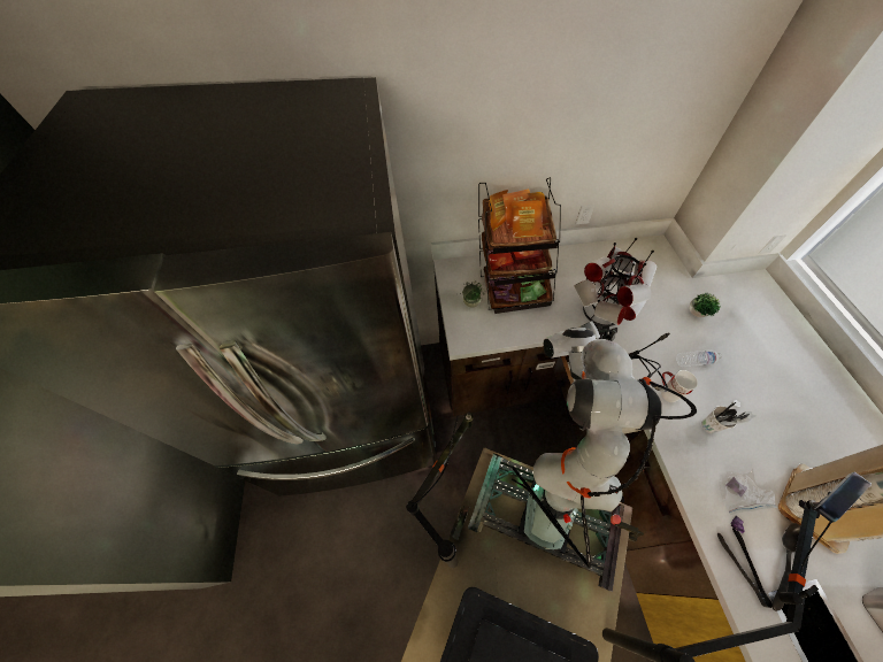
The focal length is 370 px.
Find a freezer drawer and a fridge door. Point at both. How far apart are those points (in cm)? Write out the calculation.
Freezer drawer: pixel (411, 448), depth ≈ 180.2 cm
Fridge door: pixel (76, 337), depth ≈ 74.4 cm
Offset across the image ≈ 72.4 cm
Depth offset = 180.2 - 74.4 = 105.8 cm
Total distance = √(offset across the image² + depth offset²) = √(72.4² + 105.8²) = 128.2 cm
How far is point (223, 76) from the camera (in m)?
1.166
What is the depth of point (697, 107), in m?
1.568
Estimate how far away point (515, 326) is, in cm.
176.6
